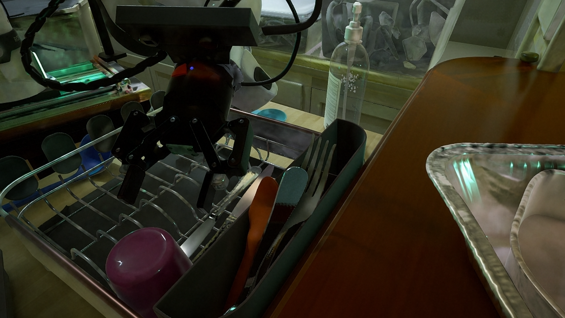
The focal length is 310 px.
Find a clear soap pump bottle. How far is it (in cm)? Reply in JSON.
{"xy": [352, 66], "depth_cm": 53.9}
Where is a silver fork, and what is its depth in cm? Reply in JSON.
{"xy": [306, 211], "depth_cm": 26.1}
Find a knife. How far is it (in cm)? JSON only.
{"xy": [208, 225], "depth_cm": 39.8}
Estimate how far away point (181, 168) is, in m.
0.560
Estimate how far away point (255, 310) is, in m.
0.220
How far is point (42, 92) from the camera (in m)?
0.763
